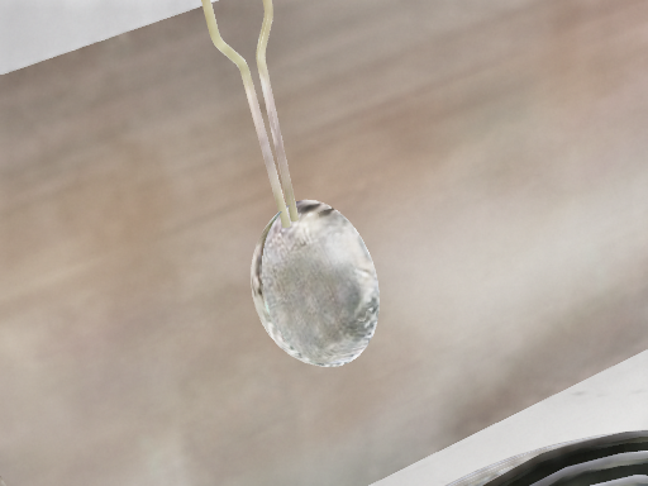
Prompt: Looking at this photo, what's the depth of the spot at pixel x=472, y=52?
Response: The distance from the camera to the spot at pixel x=472, y=52 comes out to 51.3 cm.

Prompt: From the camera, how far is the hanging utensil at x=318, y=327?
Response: Looking through the camera, the hanging utensil at x=318, y=327 is about 43.3 cm away.

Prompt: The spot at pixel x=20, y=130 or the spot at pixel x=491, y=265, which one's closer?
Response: In the comparison between the spot at pixel x=491, y=265 and the spot at pixel x=20, y=130, the closer to the camera is the spot at pixel x=20, y=130.

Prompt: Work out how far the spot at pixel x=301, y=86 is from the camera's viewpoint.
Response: The z-distance from the camera to the spot at pixel x=301, y=86 is 48.9 cm.

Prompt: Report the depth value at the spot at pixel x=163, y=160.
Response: From where the picture was taken, the spot at pixel x=163, y=160 is about 47.2 cm away.

